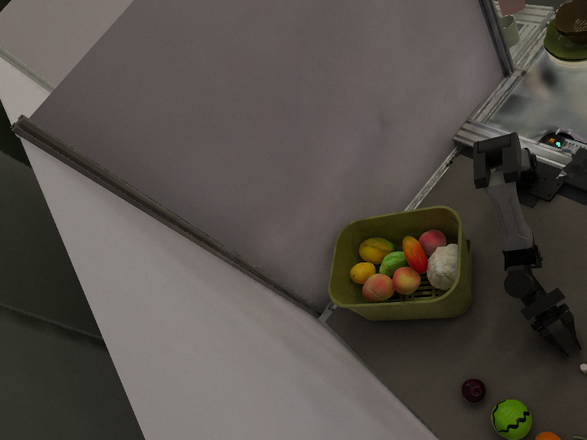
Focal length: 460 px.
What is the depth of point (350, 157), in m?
1.31
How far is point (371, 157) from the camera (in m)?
1.36
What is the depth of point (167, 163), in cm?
99.6
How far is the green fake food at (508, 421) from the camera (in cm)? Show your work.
Physical size ~ 8.5 cm
Opposite edges: (498, 432), (525, 405)
Size in the image = sqrt((525 - 498)**2 + (432 - 405)**2) = 38 px
Depth = focal length * physical size / size in the image = 460 * 8.5 / 38 = 102.9 cm
